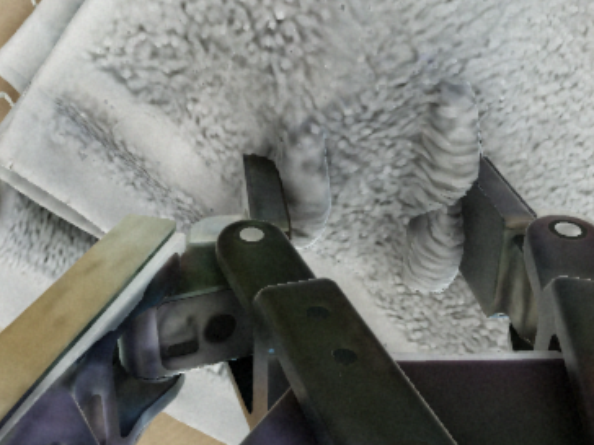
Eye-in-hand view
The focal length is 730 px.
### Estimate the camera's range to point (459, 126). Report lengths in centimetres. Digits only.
14.6

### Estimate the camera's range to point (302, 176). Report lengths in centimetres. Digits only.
14.5

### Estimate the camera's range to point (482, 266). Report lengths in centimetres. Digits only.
14.8

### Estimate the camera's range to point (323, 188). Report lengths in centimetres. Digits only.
14.6

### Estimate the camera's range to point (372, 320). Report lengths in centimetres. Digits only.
19.6

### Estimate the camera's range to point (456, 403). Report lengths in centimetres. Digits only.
9.3

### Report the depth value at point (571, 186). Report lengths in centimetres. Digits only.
17.6

